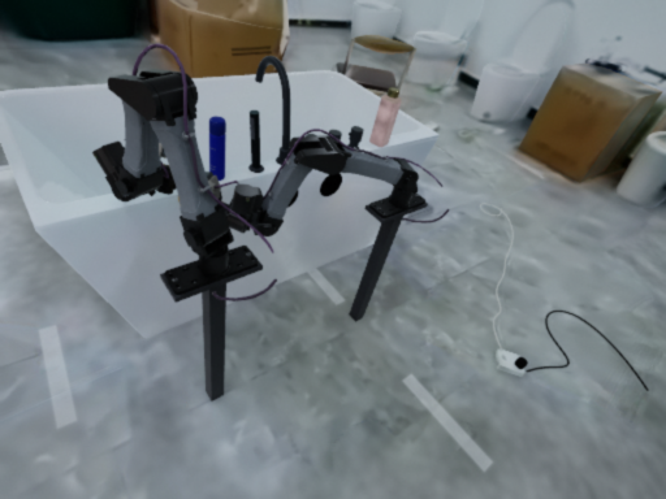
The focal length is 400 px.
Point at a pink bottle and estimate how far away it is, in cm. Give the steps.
Pixel: (389, 115)
Edge pixels: (377, 145), (395, 87)
Apparent size = sqrt((395 - 377)**2 + (145 - 87)**2) = 61 px
Actual size ~ 21.5 cm
Depth = focal length * actual size / apparent size = 400 * 21.5 / 61 = 141.0 cm
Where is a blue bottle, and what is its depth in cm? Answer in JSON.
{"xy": [219, 163], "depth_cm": 112.2}
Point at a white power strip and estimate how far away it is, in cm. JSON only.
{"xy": [515, 365], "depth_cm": 154.8}
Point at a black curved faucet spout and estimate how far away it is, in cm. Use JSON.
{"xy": [281, 159], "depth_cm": 128.4}
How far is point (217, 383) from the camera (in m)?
1.20
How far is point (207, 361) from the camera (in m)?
1.13
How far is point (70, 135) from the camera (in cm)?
145.1
